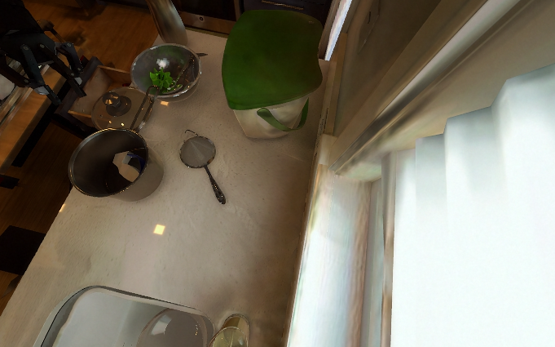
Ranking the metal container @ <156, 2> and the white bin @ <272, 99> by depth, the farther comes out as the metal container.
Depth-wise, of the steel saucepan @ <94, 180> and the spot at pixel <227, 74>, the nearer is the spot at pixel <227, 74>.
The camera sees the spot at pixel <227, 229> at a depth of 53 centimeters.
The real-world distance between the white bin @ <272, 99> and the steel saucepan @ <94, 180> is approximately 49 centimeters.
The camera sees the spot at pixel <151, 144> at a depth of 58 centimeters.
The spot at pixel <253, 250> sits 52 centimeters from the camera.
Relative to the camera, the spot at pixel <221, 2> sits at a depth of 160 centimeters.
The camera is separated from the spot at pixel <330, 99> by 55 centimeters.
